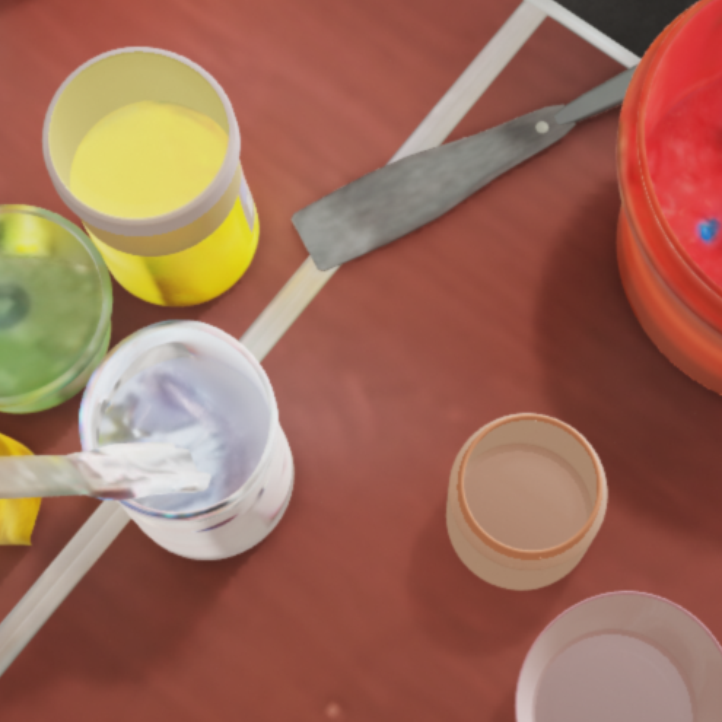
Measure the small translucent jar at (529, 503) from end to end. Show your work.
Physical size ≈ 8.5 cm
Edges: (452, 465), (594, 536)
Size in the image = √((594 - 452)² + (536 - 465)²) = 159 px
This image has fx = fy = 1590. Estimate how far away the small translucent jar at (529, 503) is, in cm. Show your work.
Depth = focal length · physical size / size in the image = 1590 · 8.5 / 159 = 85.0 cm
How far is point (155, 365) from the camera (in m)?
0.864
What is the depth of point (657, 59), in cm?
84.5
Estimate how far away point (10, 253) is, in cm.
91.9
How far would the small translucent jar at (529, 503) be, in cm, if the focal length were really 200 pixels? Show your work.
Depth = focal length · physical size / size in the image = 200 · 8.5 / 159 = 10.7 cm
